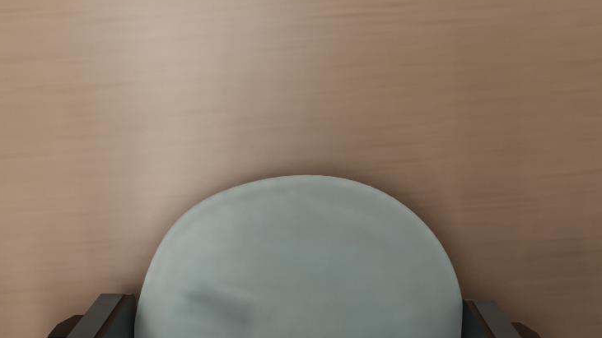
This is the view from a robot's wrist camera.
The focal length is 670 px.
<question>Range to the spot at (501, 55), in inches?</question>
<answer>5.8 in</answer>
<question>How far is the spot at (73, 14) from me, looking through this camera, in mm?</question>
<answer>147 mm</answer>
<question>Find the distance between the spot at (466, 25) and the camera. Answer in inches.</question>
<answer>5.8 in</answer>
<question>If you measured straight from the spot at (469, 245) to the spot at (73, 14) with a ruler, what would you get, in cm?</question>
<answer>10.3 cm</answer>
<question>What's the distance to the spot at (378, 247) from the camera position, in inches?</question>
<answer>5.7 in</answer>
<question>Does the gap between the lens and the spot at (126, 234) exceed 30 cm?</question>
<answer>no</answer>
